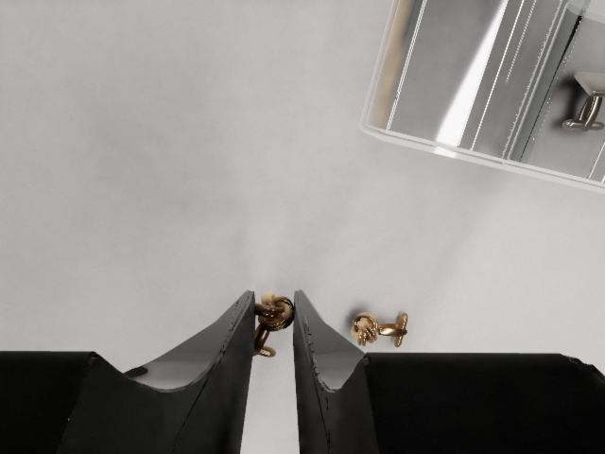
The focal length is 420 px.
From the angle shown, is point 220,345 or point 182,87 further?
point 182,87

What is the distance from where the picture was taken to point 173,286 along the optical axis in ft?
0.605

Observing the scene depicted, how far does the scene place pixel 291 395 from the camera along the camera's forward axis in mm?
206

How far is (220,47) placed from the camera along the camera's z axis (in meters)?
0.157

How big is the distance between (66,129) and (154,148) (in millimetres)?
33

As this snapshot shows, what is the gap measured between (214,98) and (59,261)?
95 millimetres

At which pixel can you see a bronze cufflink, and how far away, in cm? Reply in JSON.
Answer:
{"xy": [267, 309], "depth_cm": 13.9}

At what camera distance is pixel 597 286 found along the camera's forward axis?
20.0 centimetres

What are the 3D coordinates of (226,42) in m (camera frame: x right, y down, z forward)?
(-0.028, -0.069, 0.156)

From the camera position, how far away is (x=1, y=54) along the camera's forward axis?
0.152 metres

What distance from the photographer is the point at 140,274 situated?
7.16 inches

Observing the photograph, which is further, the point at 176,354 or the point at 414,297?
the point at 414,297

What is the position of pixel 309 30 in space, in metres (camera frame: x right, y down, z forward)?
(0.003, -0.074, 0.157)

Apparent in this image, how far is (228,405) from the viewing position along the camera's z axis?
9.7 cm

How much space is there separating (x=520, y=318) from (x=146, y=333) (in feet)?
0.578

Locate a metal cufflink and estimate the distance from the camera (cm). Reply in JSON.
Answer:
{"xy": [593, 81], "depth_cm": 16.0}

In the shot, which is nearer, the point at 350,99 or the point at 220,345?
the point at 220,345

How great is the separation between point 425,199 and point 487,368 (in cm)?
15.5

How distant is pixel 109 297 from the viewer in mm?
184
